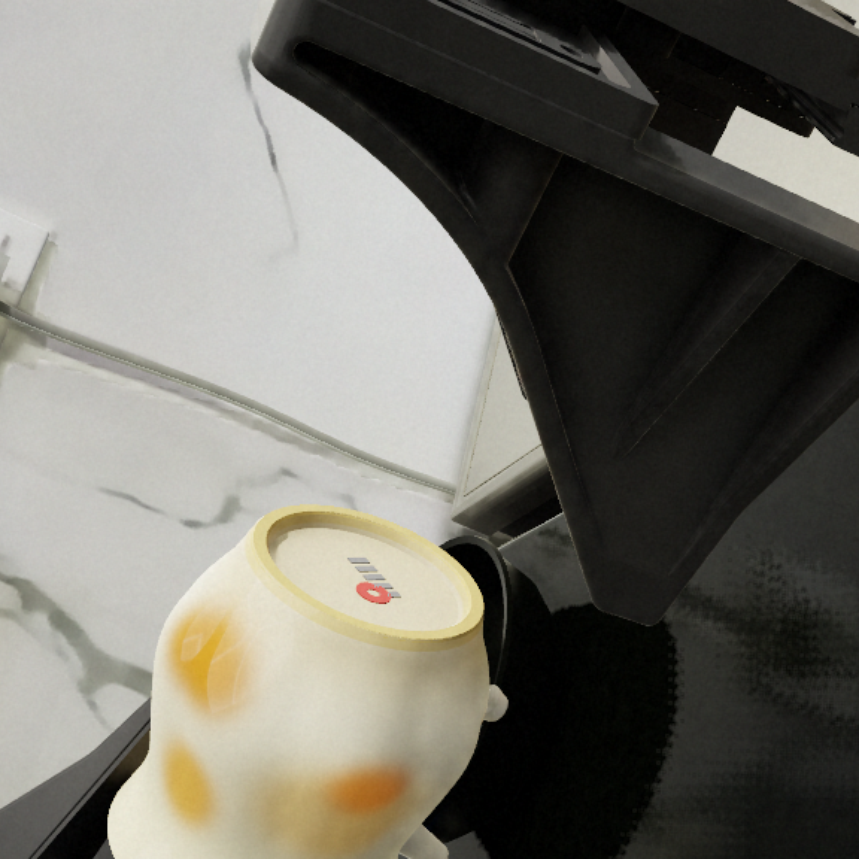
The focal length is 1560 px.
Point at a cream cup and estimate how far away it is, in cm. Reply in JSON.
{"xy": [301, 743], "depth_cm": 27.7}
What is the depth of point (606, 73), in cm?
21.4
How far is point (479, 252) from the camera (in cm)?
21.0
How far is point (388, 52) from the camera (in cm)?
18.9
